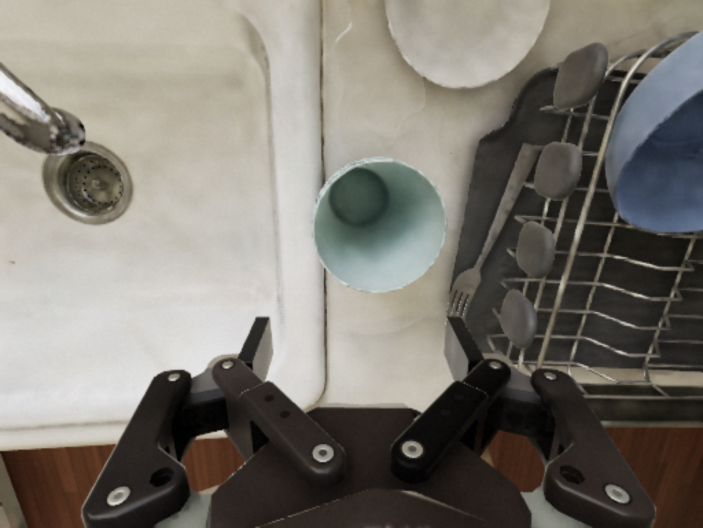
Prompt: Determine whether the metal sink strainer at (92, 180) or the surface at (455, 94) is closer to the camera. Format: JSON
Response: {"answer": "surface at (455, 94)"}

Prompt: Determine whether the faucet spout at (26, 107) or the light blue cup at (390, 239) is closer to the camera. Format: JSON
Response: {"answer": "faucet spout"}

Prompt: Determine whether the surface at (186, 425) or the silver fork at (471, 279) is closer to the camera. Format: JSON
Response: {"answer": "surface at (186, 425)"}

